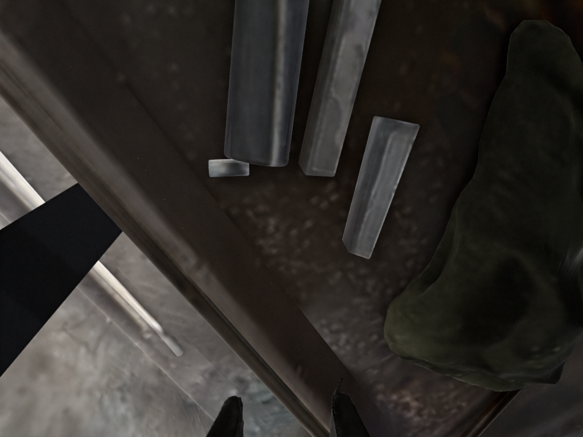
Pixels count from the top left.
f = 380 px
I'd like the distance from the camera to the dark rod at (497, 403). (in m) 0.192 m
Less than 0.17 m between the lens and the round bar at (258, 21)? yep
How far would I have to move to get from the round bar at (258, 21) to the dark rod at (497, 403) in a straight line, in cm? 20.6 cm
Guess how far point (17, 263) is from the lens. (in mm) 203 mm
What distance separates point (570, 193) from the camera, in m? 0.126 m
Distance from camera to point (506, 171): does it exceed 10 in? nope
